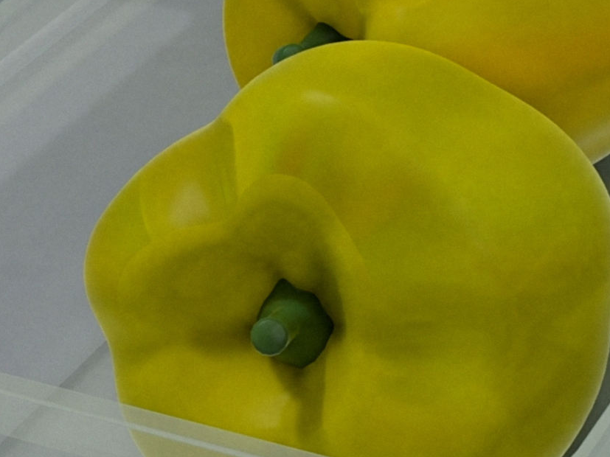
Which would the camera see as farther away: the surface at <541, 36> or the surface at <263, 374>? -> The surface at <541, 36>.
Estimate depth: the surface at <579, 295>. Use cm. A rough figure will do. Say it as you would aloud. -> Thirty-three centimetres.
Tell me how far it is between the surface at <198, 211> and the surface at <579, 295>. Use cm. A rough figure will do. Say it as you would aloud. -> Six centimetres.
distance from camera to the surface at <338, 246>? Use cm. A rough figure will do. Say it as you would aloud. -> Thirty-two centimetres.
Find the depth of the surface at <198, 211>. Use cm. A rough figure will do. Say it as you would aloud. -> Thirty-three centimetres.
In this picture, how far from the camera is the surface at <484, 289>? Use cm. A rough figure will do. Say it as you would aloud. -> Thirty-two centimetres.
